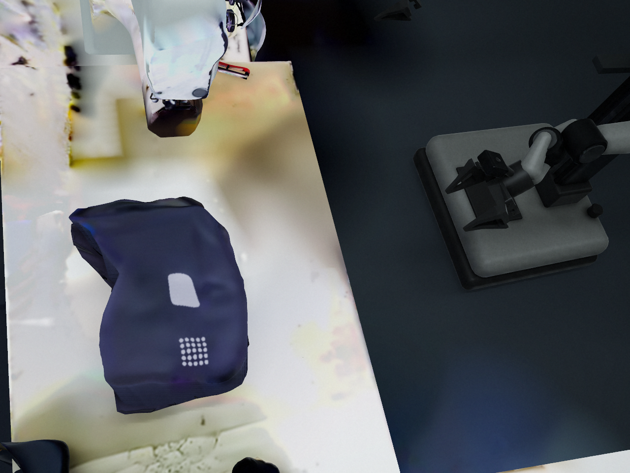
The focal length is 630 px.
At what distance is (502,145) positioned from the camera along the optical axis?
1.982 metres

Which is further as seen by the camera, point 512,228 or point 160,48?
point 512,228

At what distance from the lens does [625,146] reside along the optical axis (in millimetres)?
1118

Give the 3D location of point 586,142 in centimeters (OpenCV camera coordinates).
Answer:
(46.7, -16.2, 107.9)

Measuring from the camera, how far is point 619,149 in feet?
3.674

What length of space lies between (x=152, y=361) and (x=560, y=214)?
1506 millimetres

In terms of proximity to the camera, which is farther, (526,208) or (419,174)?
(419,174)

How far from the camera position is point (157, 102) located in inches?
33.65

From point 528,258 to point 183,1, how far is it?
1454 mm

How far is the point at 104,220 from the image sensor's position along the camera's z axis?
781mm

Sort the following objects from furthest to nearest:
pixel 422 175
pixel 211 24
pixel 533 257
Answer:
pixel 422 175
pixel 533 257
pixel 211 24

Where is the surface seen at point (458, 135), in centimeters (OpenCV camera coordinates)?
(44.8, -31.5, 196.1)

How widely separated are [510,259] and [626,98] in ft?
1.712

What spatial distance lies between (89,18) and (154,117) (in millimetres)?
362

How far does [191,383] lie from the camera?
0.771 metres

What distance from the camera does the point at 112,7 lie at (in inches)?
37.13

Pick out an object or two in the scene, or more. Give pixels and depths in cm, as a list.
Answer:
- dark fabric (165, 271): 78.4 cm

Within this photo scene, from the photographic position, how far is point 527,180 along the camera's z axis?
1.122 m
